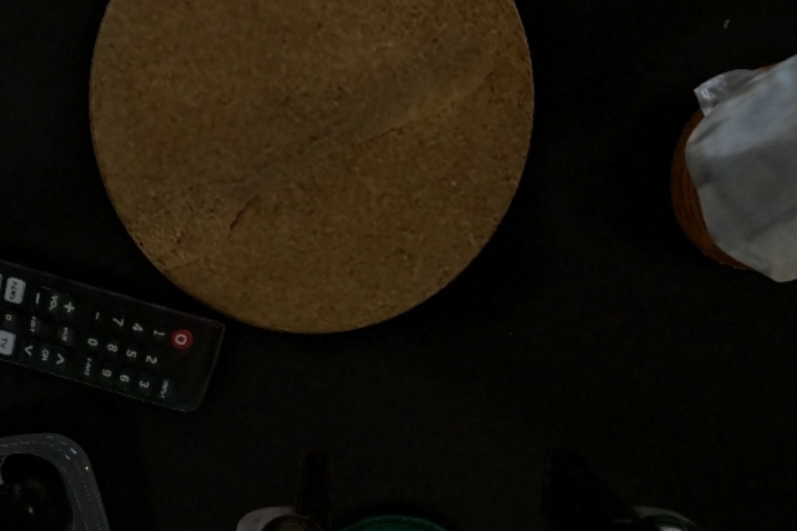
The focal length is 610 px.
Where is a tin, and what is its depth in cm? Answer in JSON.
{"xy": [787, 124], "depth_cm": 19.3}
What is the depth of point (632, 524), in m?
0.123
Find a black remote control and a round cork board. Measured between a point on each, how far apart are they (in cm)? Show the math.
Black remote control: pixel (125, 336), depth ≈ 26.5 cm
Round cork board: pixel (272, 13), depth ≈ 24.5 cm
Difference in the image plane ≈ 14.5 cm
Depth difference = 26.5 − 24.5 = 2.0 cm
Distance = √(difference in the image plane² + depth difference²) = √(14.5² + 2.0²) = 14.6 cm
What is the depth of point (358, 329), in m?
0.282
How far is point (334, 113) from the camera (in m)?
0.252
